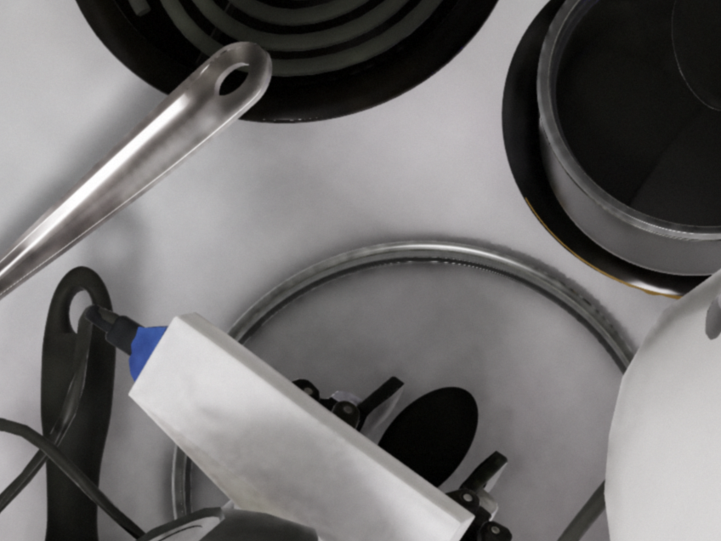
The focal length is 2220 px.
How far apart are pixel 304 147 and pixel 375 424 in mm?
173

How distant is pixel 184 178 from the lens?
110.0cm

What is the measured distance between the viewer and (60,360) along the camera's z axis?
3.206 ft

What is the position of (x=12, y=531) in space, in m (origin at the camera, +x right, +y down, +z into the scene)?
(-0.163, 0.122, 1.040)

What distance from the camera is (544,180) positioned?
108.8 cm

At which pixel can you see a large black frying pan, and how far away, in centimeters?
(190, 109), 98.0 centimeters

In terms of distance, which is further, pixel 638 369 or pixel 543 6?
pixel 543 6

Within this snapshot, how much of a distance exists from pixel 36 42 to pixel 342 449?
1.318 feet

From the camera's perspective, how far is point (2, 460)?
3.453 ft

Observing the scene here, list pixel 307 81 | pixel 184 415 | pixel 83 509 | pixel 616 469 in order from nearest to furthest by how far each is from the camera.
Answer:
pixel 616 469
pixel 184 415
pixel 83 509
pixel 307 81

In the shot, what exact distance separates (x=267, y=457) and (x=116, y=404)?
0.26 m

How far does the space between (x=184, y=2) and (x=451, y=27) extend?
0.15 m

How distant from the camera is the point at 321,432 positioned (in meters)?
0.81

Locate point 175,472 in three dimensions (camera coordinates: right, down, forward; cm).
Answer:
(-8.6, 9.4, 103.4)

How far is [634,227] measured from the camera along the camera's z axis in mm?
1006

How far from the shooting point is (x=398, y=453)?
3.222 feet

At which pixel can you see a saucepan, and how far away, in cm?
[682, 263], 103.0 cm

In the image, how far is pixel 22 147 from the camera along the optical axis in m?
1.11

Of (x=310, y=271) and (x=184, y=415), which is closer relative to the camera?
(x=184, y=415)
